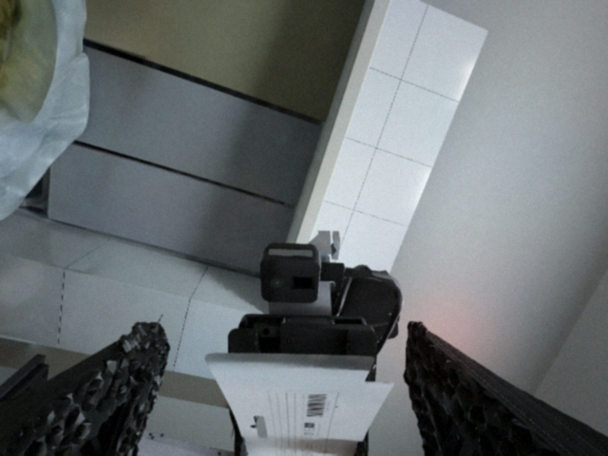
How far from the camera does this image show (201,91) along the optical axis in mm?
742

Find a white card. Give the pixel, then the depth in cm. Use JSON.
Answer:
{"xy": [326, 421], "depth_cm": 14.0}

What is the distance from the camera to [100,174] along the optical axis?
79.3 centimetres

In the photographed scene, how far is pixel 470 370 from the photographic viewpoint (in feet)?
0.222

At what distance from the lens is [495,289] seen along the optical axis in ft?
5.493

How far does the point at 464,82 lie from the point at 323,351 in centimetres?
155.0

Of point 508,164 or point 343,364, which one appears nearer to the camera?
point 343,364

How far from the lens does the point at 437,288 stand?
64.73 inches

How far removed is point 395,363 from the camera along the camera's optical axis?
1747 millimetres

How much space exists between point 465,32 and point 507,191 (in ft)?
2.541

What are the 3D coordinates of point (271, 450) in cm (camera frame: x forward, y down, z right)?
(16.6, 12.2, -1.8)

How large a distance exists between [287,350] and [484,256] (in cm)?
170.4

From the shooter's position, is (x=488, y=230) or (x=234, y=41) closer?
(x=234, y=41)

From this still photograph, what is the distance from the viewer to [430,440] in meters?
0.079

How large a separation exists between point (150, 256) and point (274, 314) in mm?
717

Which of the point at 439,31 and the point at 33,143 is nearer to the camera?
the point at 33,143

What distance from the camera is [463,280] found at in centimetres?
164.5

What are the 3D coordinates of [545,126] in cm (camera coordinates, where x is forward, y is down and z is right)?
(146.7, -49.0, 117.1)
